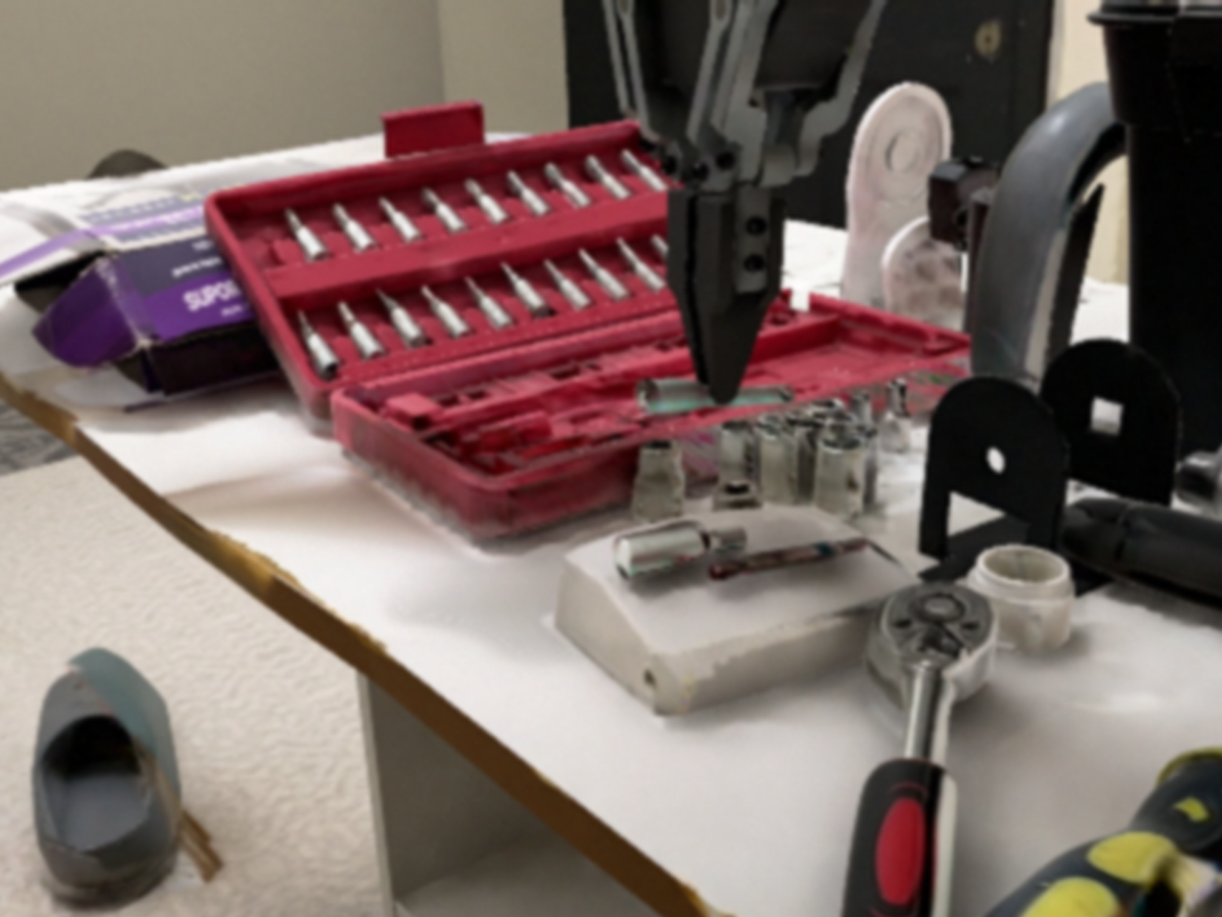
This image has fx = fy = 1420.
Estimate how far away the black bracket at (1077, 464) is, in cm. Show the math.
Actual span ~ 6.9 cm
Opposite edges: (928, 451), (1176, 474)
Apparent span = sqrt((1176 - 928)**2 + (474 - 451)**2) = 249 px
Depth = focal length * actual span / apparent span = 1420 * 6.9 / 249 = 39.3 cm
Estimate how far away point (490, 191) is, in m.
0.68
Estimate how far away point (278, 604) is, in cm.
45.4
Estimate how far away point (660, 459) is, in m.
0.46
